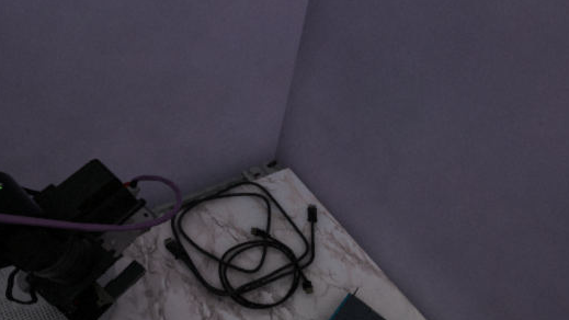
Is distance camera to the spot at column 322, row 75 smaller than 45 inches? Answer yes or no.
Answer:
yes
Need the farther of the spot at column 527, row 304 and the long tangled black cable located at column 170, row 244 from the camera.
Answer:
the long tangled black cable located at column 170, row 244
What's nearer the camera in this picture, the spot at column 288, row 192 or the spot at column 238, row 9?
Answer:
the spot at column 238, row 9
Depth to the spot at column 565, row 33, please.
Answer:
about 18.0 inches
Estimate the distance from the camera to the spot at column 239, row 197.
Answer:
about 35.3 inches
